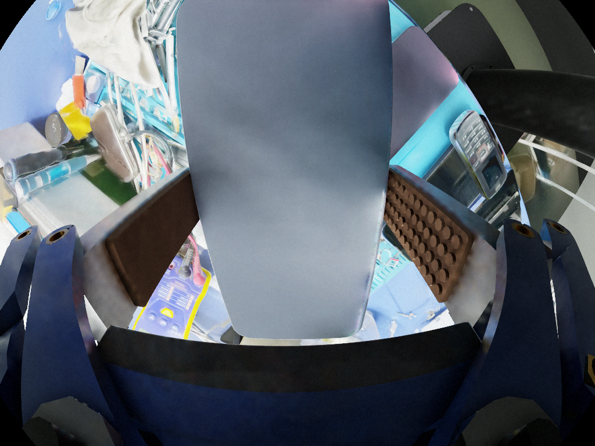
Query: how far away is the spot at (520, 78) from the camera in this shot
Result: 27.6 centimeters.
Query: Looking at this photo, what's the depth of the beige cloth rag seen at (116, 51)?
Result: 11.8 centimeters.
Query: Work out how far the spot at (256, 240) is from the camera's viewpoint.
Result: 9.3 centimeters.
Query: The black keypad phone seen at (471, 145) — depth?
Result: 17.7 centimeters.
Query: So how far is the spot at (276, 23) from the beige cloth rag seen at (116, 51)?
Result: 17.5 centimeters.
